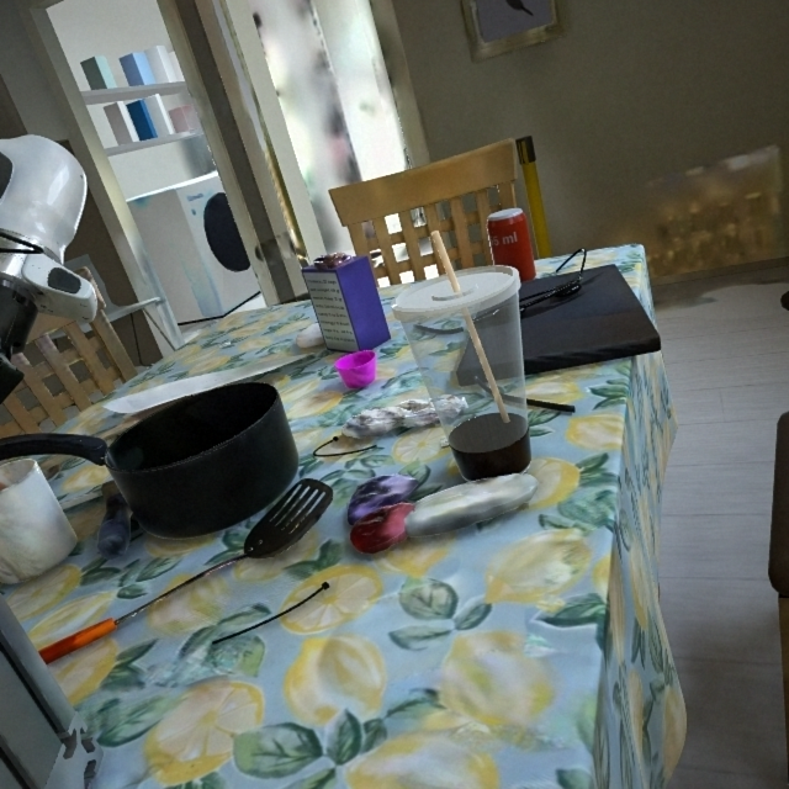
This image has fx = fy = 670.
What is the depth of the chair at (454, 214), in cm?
147.9
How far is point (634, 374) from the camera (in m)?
0.764
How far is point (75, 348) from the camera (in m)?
1.296
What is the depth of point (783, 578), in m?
0.818
